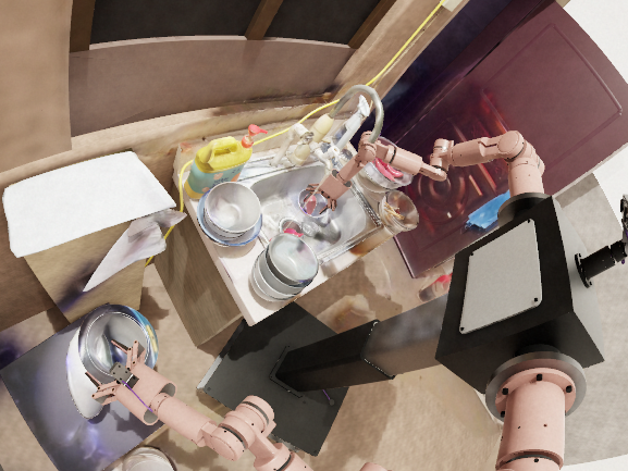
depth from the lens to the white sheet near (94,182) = 62 centimeters
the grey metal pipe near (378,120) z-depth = 84 centimeters
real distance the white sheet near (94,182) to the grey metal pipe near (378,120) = 73 centimeters
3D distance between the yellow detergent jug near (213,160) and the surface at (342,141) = 64 centimeters
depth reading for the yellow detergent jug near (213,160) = 76 centimeters
